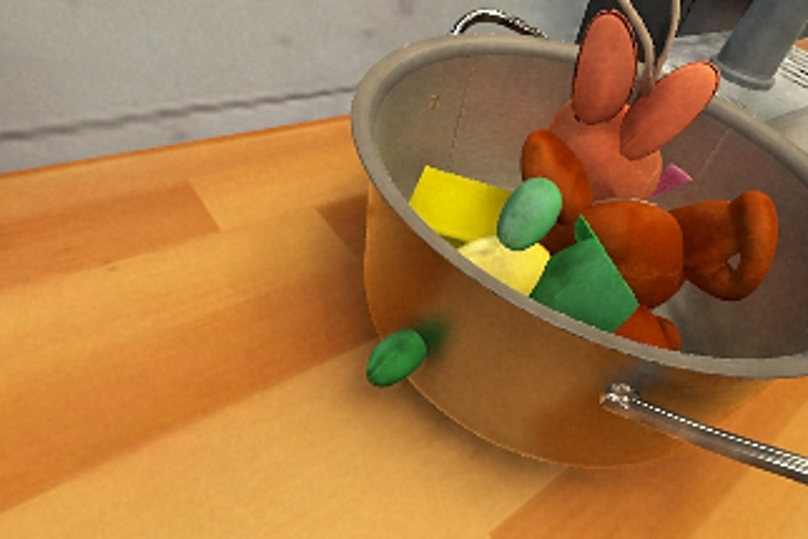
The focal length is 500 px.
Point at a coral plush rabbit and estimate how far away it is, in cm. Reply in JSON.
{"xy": [621, 169], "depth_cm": 13.4}
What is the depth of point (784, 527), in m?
0.131
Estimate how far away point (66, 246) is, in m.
0.143
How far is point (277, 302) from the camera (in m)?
0.146
